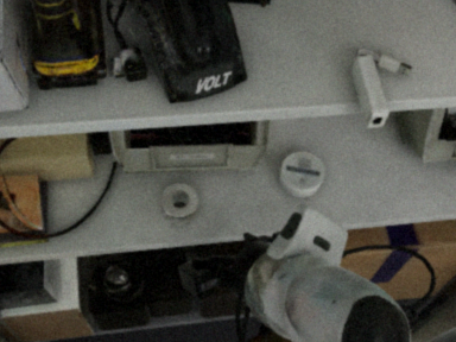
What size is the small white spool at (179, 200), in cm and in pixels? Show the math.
True size ≈ 6.0 cm
Opposite edges: (179, 182), (179, 225)
Size in pixels = 225 − 182 = 43 px
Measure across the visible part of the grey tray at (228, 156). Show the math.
True size ≈ 20.7 cm
Opposite edges: (114, 154), (268, 144)
Size in pixels = √((268 − 114)² + (154 − 144)²) = 154 px
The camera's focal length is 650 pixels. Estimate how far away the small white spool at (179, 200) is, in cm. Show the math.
Distance from the camera = focal length × true size / size in pixels = 650 × 6.0 / 43 = 90.7 cm
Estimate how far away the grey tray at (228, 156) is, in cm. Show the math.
Distance from the camera = focal length × true size / size in pixels = 650 × 20.7 / 154 = 87.4 cm
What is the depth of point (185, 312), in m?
1.282
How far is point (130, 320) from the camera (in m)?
1.220
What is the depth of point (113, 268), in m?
1.148
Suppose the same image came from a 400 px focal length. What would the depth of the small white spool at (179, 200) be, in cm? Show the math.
Distance from the camera = focal length × true size / size in pixels = 400 × 6.0 / 43 = 55.8 cm
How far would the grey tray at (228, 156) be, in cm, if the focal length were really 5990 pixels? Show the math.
Distance from the camera = focal length × true size / size in pixels = 5990 × 20.7 / 154 = 805.1 cm
